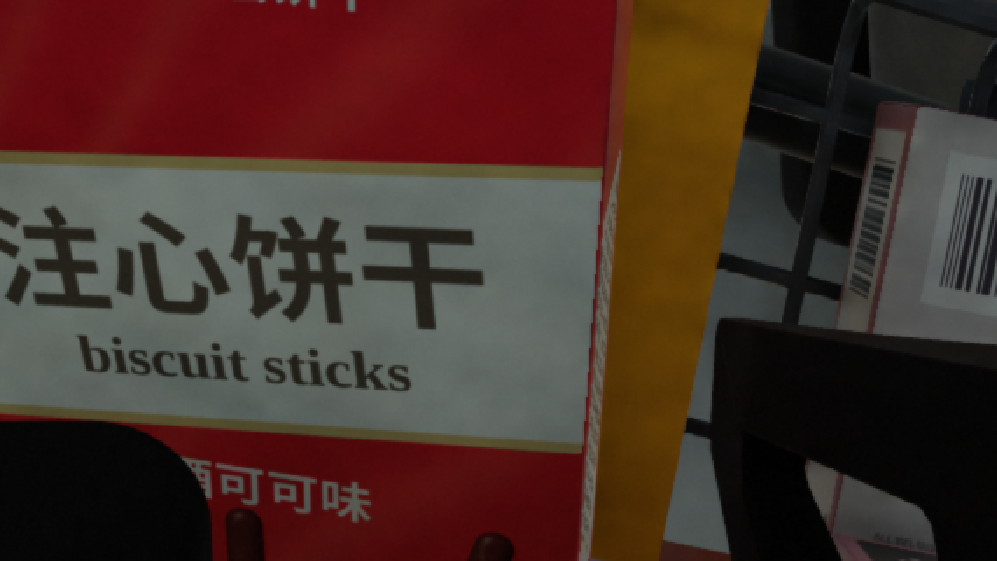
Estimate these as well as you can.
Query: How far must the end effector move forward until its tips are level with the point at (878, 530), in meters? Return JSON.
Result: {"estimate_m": 0.070}
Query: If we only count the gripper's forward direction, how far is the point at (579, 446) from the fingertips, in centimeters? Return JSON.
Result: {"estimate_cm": 1.1}
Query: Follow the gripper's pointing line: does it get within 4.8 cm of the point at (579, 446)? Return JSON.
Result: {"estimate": true}
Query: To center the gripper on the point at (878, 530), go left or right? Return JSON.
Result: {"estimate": "right"}
